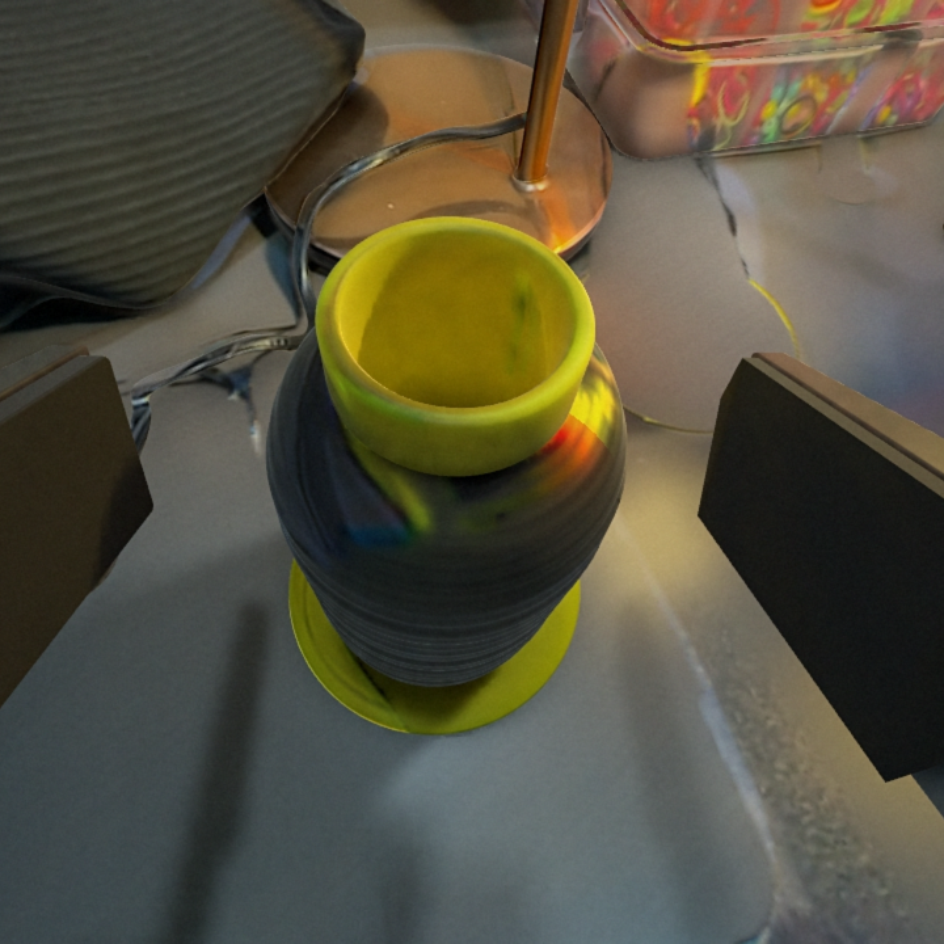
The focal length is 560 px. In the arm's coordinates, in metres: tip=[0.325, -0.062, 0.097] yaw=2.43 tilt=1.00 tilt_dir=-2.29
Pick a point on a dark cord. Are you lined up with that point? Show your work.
Dark cord: pixel (173, 373)
Going straight down, the gripper lands at: (430, 511)
Offset right in the image ≈ -0.072 m
Offset up in the image ≈ 0.059 m
Image right, in the arm's axes = (cos(yaw), sin(yaw)) = (cos(2.43), sin(2.43)) = (-0.757, 0.653)
Image up, in the arm's axes = (-sin(yaw), cos(yaw)) = (-0.653, -0.757)
Move = offset right × image right + offset up × image up = -0.072 × (-0.757, 0.653) + 0.059 × (-0.653, -0.757) = (0.016, -0.092) m
New position = tip + move = (0.325, -0.062) + (0.016, -0.092) = (0.341, -0.154) m
Distance to move = √(0.016² + (-0.092)²) = 0.093 m
Lined up (within 0.02 m)? 0.093 ≥ 0.02, so no
